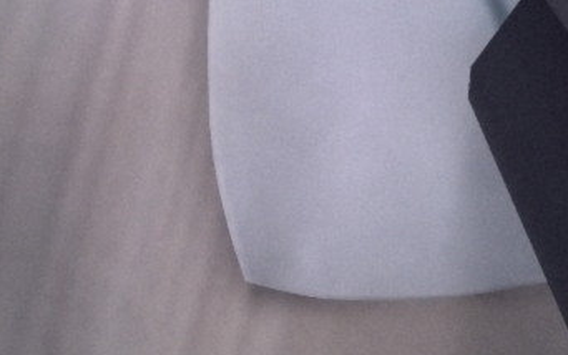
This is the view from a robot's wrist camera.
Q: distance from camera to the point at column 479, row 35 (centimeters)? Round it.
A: Looks like 13 cm.
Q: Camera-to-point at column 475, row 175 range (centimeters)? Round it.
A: The depth is 13 cm.
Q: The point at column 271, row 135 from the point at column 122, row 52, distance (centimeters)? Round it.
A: Just about 2 cm.
